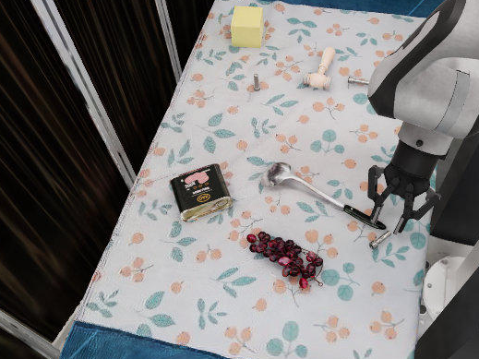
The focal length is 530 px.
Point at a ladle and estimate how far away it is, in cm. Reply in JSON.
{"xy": [274, 173], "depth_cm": 105.8}
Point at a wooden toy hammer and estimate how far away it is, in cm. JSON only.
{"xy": [318, 82], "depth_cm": 119.8}
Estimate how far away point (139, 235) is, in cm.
104.5
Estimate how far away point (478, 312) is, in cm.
95.5
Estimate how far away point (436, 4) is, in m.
1.355
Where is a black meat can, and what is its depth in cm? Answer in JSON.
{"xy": [212, 197], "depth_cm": 103.6}
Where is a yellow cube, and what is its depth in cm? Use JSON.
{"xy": [243, 37], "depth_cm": 127.5}
